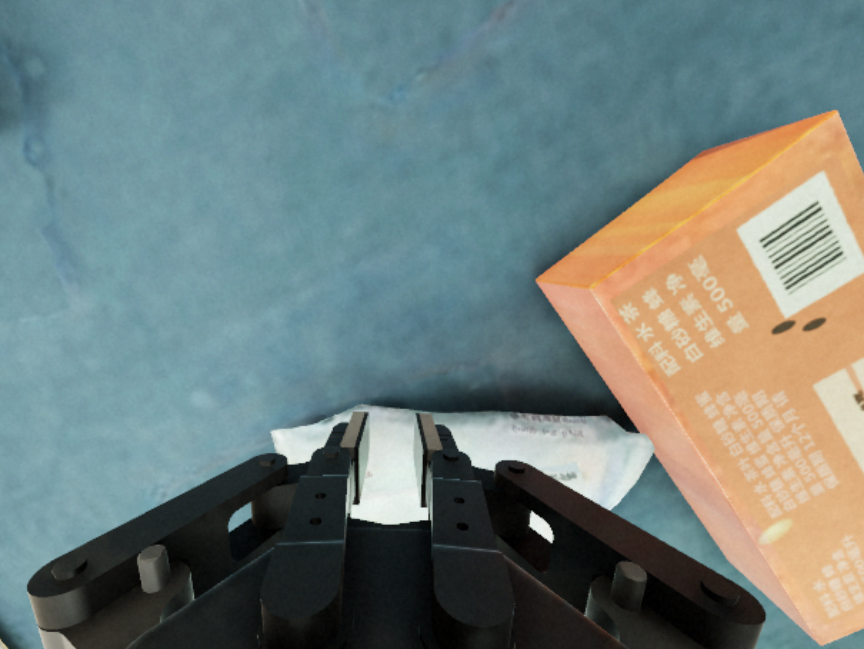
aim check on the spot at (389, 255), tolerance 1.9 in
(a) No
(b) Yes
a
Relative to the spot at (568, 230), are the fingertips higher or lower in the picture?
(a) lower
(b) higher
a
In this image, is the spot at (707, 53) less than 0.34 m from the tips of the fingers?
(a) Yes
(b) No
a
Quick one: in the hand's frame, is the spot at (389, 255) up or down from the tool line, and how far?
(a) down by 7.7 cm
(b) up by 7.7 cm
b
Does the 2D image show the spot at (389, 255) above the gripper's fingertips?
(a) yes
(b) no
a
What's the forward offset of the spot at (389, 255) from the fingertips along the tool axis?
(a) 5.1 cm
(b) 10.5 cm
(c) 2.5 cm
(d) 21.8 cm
a
